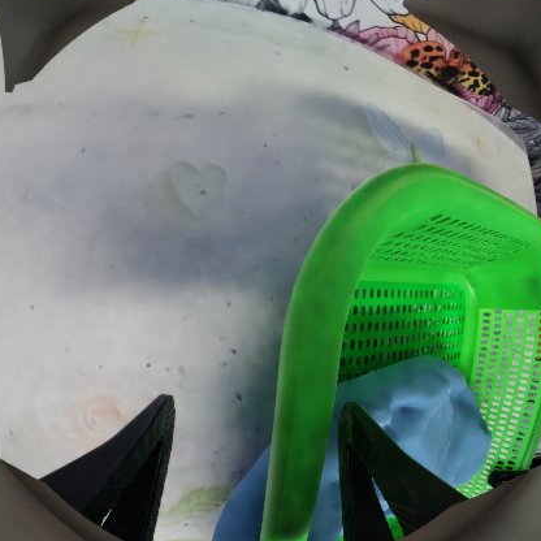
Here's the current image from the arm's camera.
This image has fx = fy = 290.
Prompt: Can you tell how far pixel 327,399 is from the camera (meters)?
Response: 0.072

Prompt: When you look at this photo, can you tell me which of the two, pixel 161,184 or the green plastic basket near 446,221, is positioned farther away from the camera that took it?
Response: pixel 161,184

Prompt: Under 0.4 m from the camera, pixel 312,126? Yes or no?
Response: yes

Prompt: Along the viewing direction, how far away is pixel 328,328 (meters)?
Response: 0.072

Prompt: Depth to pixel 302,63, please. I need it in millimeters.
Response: 183

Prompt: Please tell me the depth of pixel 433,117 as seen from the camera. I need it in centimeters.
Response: 23.1

